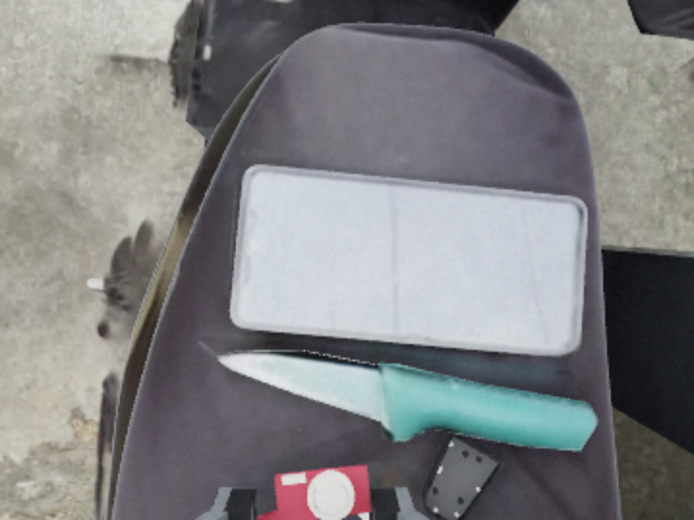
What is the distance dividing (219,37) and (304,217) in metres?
0.283

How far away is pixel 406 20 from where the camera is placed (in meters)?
0.411

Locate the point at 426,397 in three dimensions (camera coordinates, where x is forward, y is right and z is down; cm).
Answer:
(21.5, 3.5, 6.1)

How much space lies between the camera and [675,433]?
1.196ft

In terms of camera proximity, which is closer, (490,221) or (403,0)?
(490,221)

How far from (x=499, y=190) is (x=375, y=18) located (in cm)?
27.7

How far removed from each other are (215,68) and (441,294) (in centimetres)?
31.3

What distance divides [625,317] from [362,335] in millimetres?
309

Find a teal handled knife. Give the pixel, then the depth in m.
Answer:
(509, 420), 0.220 m

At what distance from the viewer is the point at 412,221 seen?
213 mm

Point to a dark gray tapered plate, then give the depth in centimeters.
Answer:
(447, 499), 22.9 centimeters

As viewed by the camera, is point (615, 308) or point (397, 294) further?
point (615, 308)

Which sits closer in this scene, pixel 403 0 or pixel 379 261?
pixel 379 261

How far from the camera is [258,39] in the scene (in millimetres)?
399

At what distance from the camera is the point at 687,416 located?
354 millimetres

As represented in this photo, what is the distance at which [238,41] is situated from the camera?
0.397 meters

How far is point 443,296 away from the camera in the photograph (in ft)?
0.710

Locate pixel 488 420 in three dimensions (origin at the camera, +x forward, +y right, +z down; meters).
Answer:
(0.219, 0.064, 0.072)

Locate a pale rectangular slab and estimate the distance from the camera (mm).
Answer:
(341, 263), 210 mm

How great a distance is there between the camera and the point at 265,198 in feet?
0.673
